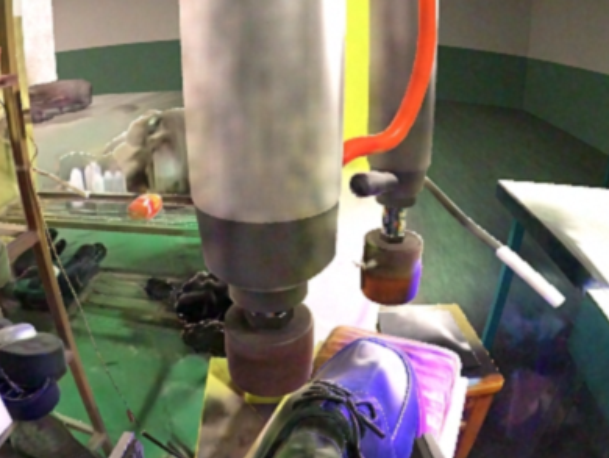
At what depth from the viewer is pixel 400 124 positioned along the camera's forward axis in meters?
0.183

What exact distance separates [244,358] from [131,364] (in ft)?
5.326

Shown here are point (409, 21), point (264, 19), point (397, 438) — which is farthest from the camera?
point (397, 438)

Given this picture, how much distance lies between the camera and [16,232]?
1.768 ft

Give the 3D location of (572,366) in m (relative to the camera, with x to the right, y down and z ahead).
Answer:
(0.633, 0.317, 0.886)

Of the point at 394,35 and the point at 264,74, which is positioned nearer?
the point at 264,74

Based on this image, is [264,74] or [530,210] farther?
[530,210]

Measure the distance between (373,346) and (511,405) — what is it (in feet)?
4.388

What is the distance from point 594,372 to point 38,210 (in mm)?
1046

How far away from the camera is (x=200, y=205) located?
0.118 meters

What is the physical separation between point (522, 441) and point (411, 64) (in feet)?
4.778

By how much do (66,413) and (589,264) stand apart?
1648 millimetres

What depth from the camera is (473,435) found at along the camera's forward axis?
1.031m

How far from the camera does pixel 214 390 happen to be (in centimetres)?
62.9

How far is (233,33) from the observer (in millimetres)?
93

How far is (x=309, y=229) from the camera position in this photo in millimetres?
118

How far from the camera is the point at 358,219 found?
49.4 cm

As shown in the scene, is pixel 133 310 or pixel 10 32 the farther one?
pixel 133 310

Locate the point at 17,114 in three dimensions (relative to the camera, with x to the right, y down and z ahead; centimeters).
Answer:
(-35.8, -14.6, 46.8)

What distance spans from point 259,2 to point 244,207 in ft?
0.163

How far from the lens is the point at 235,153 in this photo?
10.5 centimetres

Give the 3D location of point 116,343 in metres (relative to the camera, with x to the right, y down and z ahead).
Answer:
(-0.765, 0.465, 1.667)

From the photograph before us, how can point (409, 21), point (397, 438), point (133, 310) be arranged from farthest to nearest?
point (133, 310) → point (397, 438) → point (409, 21)
